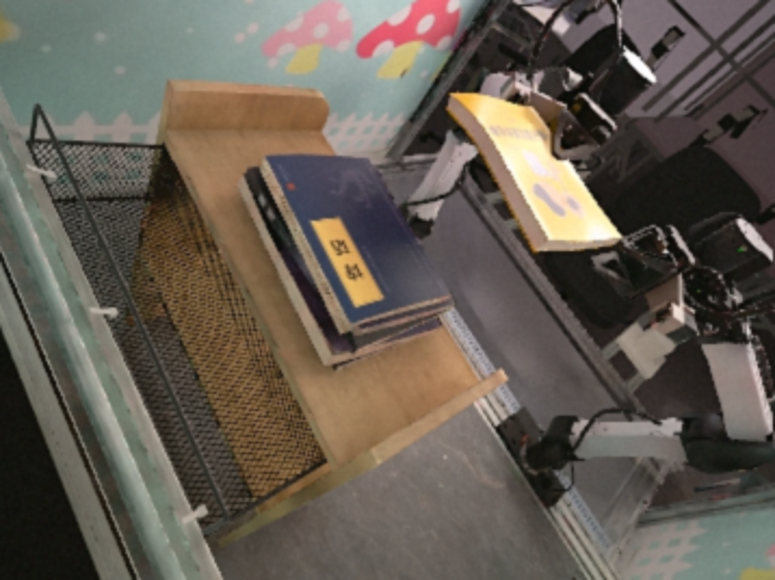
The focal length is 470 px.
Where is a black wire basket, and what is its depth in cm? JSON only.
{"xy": [178, 185], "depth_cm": 53.5}
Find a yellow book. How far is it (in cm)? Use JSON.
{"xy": [553, 185], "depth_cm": 51.8}
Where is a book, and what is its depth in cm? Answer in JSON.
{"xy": [269, 211], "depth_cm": 44.3}
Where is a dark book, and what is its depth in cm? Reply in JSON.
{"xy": [314, 323], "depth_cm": 40.2}
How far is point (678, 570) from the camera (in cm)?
93.5
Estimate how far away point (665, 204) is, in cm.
216.3
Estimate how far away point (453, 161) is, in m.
0.981
